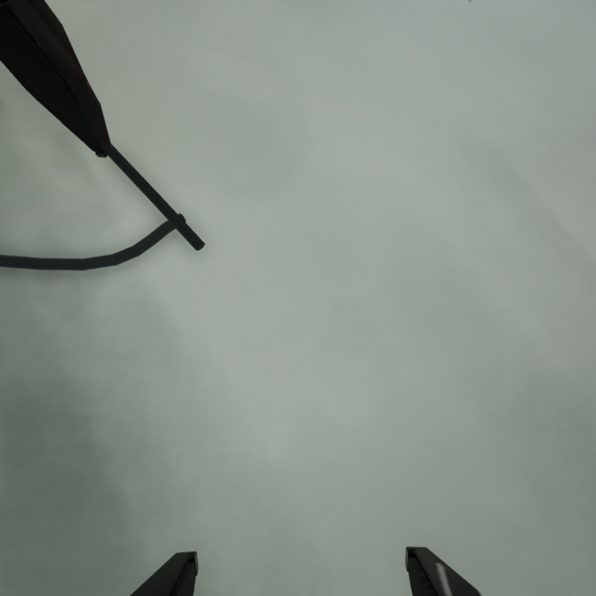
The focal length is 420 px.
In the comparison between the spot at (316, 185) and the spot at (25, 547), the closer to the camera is the spot at (25, 547).
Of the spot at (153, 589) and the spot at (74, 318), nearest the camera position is the spot at (153, 589).
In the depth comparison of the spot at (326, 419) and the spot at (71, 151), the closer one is the spot at (326, 419).
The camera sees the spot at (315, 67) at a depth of 28.0 cm.
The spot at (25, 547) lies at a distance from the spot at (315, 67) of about 29.9 cm.
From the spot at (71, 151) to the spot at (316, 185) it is 13.4 cm.
